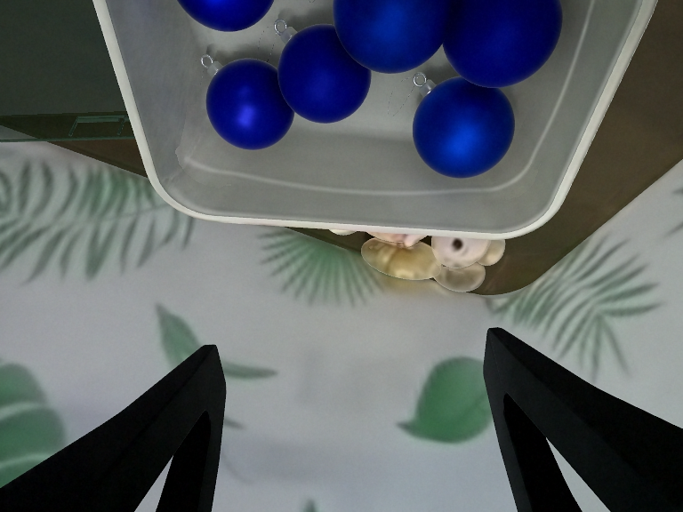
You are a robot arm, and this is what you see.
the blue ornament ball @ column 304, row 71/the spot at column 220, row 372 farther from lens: blue ornament ball @ column 304, row 71
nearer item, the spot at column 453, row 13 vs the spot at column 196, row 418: spot at column 196, row 418
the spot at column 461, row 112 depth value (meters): 0.259
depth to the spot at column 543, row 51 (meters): 0.229
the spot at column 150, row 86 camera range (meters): 0.251
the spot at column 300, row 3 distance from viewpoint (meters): 0.269
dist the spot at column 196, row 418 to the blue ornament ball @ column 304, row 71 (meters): 0.194
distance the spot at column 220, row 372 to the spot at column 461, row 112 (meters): 0.196
